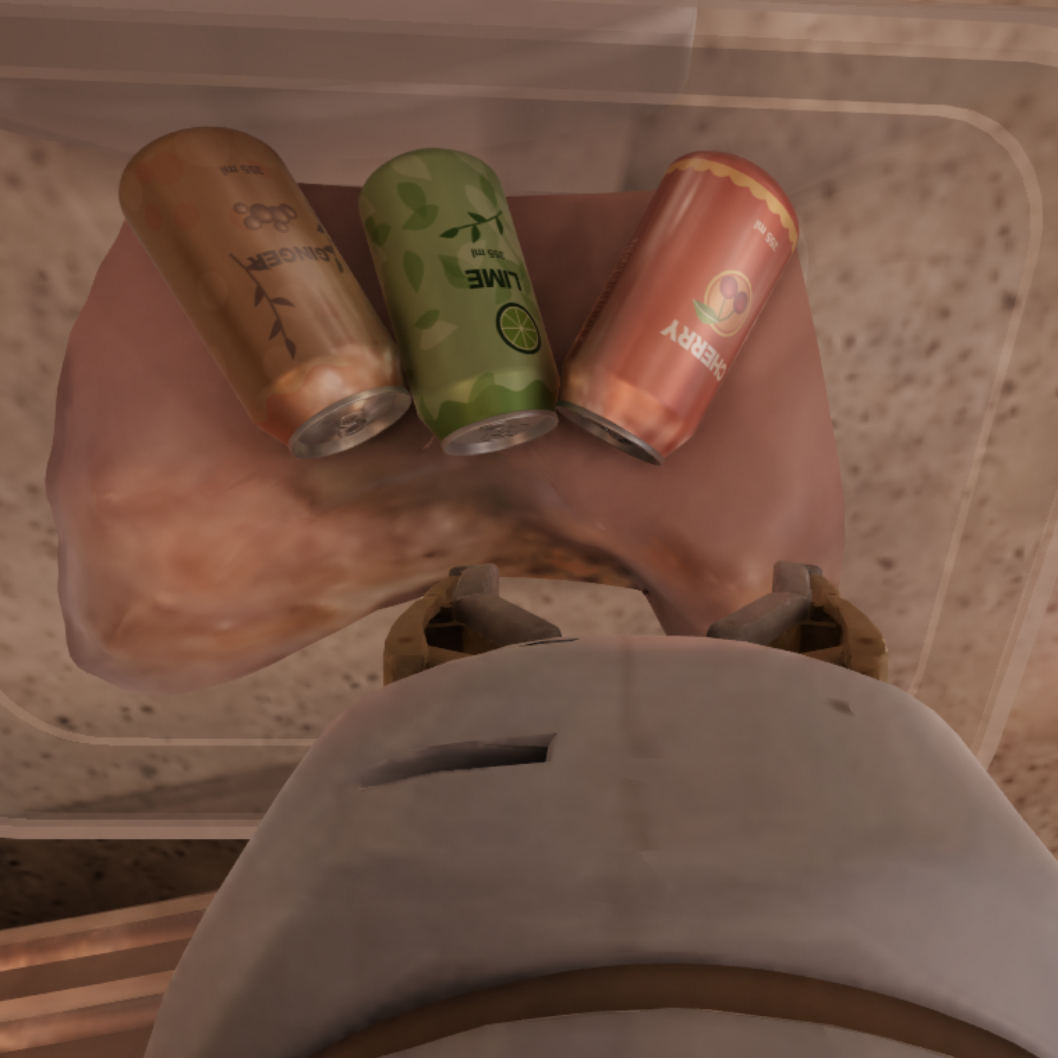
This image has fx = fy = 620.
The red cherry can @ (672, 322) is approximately 6.3 cm in width.
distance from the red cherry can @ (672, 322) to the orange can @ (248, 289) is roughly 15.9 cm
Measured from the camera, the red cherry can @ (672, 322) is 24.4 cm away.
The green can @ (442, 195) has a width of 6.3 cm.
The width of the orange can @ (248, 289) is 6.4 cm.
